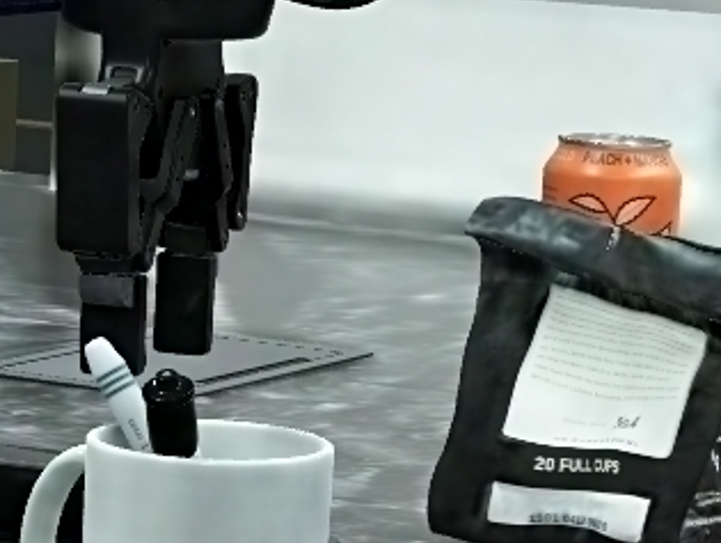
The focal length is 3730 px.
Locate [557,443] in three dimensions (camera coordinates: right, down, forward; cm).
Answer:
(8.1, 7.1, 153.7)

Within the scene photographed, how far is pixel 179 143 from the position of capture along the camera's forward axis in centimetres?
133.6

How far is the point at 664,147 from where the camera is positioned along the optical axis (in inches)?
69.06

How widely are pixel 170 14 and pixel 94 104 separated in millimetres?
49

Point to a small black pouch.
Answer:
(596, 358)

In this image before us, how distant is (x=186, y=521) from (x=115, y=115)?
0.171m

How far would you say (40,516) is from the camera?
50.33 inches

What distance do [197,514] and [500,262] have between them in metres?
0.404

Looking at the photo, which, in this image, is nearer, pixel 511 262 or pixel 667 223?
pixel 511 262

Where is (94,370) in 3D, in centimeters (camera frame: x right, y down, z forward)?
(-8.8, 3.3, 124.4)

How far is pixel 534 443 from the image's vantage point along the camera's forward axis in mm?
1541

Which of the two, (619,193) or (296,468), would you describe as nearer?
(296,468)

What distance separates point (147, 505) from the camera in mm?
1194

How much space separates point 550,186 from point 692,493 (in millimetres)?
294

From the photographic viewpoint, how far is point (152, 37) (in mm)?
1323

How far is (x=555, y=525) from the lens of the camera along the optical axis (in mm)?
1522

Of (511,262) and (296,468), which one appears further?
(511,262)

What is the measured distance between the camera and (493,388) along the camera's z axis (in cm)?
156.0

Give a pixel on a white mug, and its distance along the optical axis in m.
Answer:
(230, 523), 1.192 m
